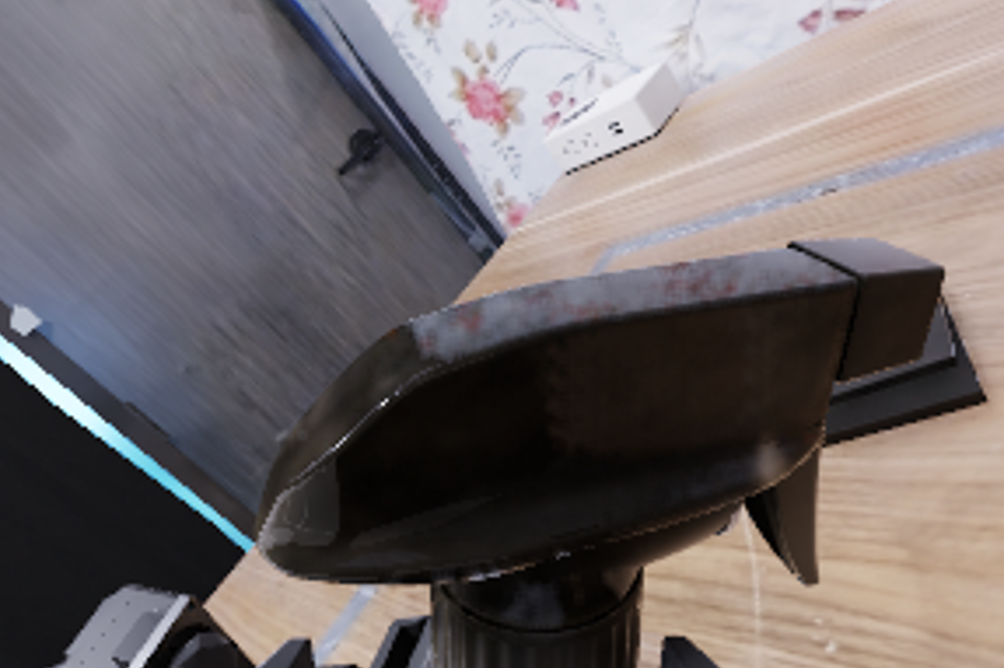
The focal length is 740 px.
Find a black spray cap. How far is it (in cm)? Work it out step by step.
Pixel: (575, 414)
Endpoints: (390, 587), (929, 259)
Size in pixels = √((929 − 390)² + (587 − 259)²) = 631 px
Real size ≈ 7.9 cm
Distance from the camera = focal length × real size ÷ size in pixels = 740 × 7.9 ÷ 631 = 9.3 cm
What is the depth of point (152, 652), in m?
0.164
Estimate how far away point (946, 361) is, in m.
0.278
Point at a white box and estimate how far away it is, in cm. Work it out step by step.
Pixel: (589, 138)
Endpoints: (552, 154), (680, 87)
Size in pixels = √((680 − 552)² + (154 − 87)²) = 144 px
Real size ≈ 15.1 cm
Distance from the camera = focal length × real size ÷ size in pixels = 740 × 15.1 ÷ 144 = 77.6 cm
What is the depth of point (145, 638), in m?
0.169
